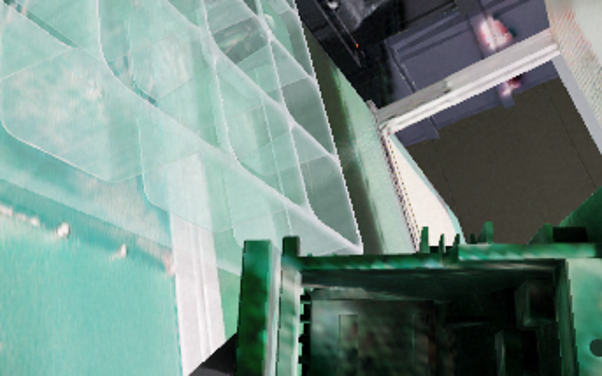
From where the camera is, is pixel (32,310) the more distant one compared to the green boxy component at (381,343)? Yes.
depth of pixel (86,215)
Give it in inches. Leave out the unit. 12.6
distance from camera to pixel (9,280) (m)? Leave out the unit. 0.263
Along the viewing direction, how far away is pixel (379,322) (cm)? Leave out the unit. 11.7
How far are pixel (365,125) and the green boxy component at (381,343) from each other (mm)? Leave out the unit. 958
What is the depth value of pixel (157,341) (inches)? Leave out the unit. 12.7
